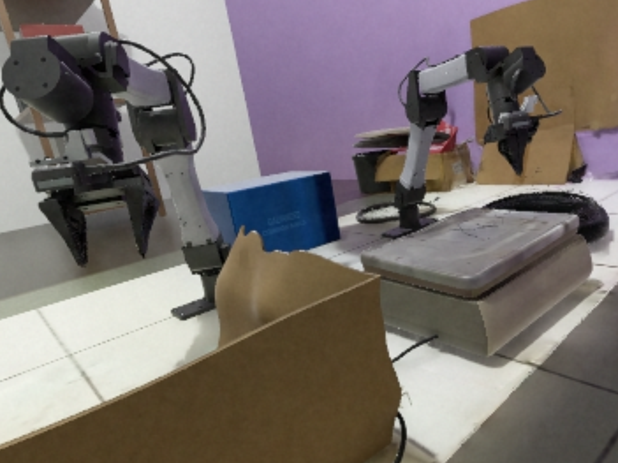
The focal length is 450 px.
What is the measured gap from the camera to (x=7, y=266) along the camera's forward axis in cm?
185.6

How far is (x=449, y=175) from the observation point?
6.117 ft

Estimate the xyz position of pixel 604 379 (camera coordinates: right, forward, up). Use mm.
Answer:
(360, 475, -179)

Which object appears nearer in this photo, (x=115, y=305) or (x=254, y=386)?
(x=254, y=386)

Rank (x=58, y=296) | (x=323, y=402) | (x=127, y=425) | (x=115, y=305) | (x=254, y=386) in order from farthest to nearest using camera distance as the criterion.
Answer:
1. (x=58, y=296)
2. (x=115, y=305)
3. (x=323, y=402)
4. (x=254, y=386)
5. (x=127, y=425)

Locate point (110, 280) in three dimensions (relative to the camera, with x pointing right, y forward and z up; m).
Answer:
(-0.532, 1.382, -0.146)

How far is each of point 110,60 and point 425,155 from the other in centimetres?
82.2

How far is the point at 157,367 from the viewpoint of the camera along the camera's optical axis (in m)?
0.766

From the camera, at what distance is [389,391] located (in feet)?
1.373

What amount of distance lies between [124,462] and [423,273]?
425mm

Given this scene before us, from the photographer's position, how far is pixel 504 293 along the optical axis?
57.0cm

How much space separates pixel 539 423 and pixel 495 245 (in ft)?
0.934

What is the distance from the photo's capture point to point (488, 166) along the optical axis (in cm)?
188.3

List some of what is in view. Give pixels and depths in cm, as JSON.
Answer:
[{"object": "digital scale", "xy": [441, 307], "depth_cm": 59.6}, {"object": "weighing scale", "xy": [472, 259], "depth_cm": 60.9}, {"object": "black power cord", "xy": [404, 442], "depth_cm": 41.0}]

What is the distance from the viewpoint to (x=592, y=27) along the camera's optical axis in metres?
1.486

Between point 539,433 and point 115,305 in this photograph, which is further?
point 115,305

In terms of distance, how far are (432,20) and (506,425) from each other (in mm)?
2048

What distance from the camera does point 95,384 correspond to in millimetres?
751
